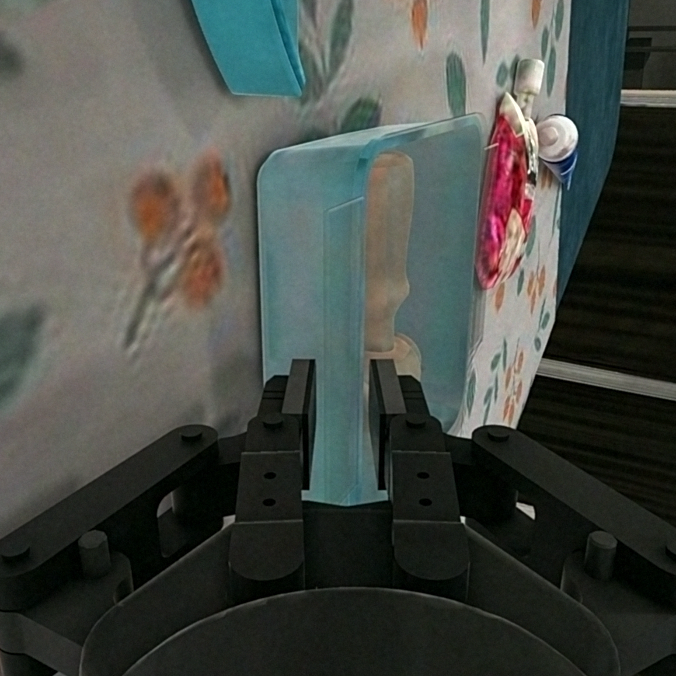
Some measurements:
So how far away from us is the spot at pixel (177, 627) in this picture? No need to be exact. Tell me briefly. The distance from the camera to the spot at pixel (177, 627) is 5 inches.
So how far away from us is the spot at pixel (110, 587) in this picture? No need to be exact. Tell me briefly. The distance from the camera to the spot at pixel (110, 587) is 5 inches.
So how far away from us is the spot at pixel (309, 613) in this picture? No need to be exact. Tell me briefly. The distance from the camera to the spot at pixel (309, 613) is 3 inches.
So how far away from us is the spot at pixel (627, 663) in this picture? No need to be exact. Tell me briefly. The distance from the camera to the spot at pixel (627, 663) is 5 inches.
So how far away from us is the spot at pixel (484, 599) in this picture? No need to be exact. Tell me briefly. The distance from the camera to the spot at pixel (484, 599) is 5 inches.
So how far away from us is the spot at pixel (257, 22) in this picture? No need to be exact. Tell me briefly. The distance from the camera to the spot at pixel (257, 22) is 7 inches.
